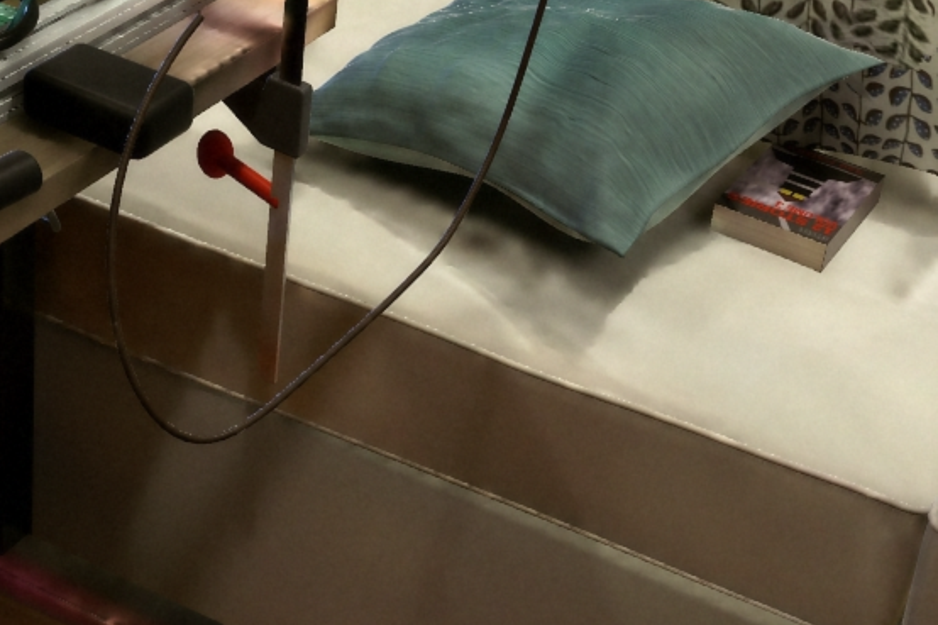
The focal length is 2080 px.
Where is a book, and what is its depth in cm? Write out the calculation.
Position in the image: (776, 214)
Opposite edges: (738, 179), (858, 226)
Size in pixels = √((858 − 738)² + (226 − 179)²) = 129 px
Real size ≈ 11.1 cm
Depth = focal length × real size ÷ size in pixels = 2080 × 11.1 ÷ 129 = 179.0 cm
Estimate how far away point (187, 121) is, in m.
1.302
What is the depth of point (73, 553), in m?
1.995
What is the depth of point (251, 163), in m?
1.768
